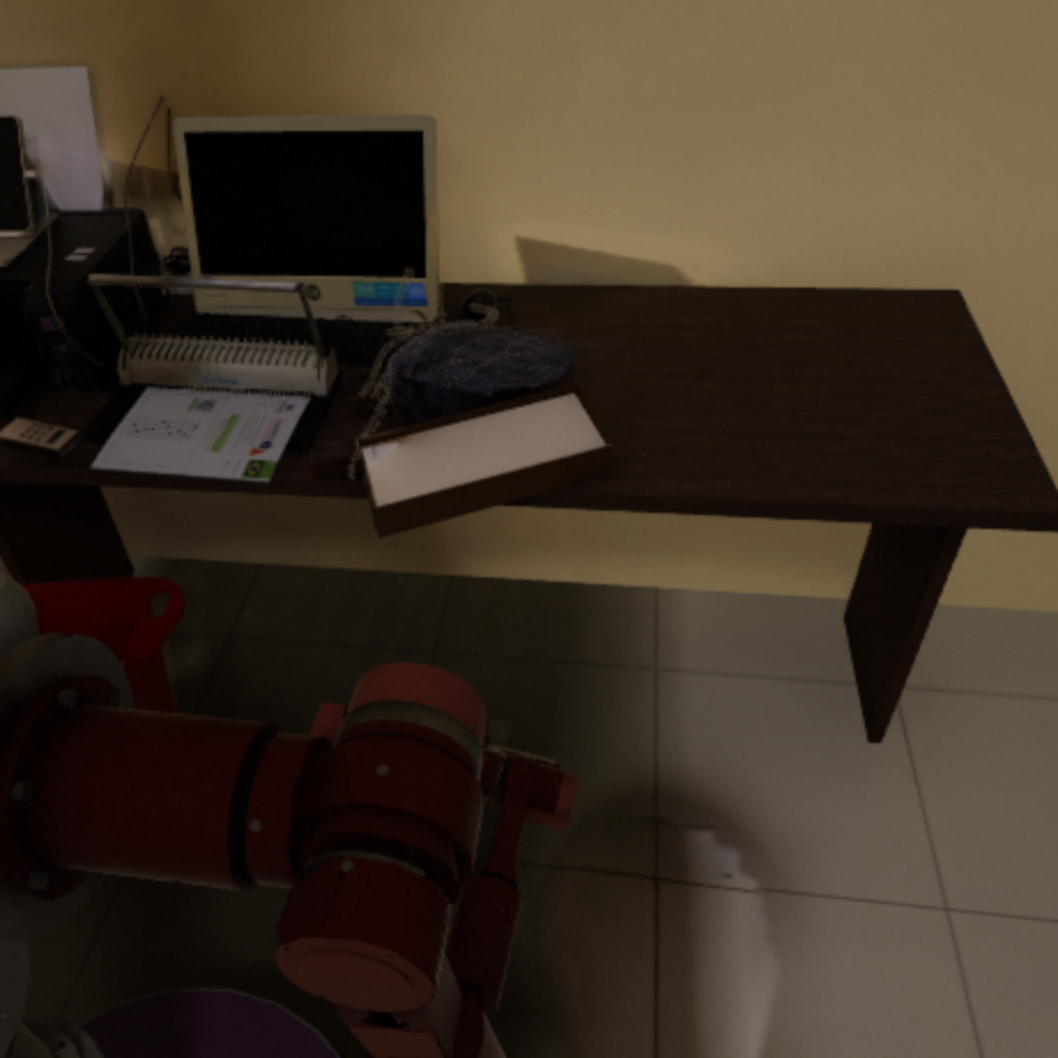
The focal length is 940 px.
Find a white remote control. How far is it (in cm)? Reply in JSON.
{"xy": [17, 438], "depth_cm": 143.2}
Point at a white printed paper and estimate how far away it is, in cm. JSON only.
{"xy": [244, 454], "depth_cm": 136.7}
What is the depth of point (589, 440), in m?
1.302
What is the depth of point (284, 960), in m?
0.461
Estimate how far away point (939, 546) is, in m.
1.553
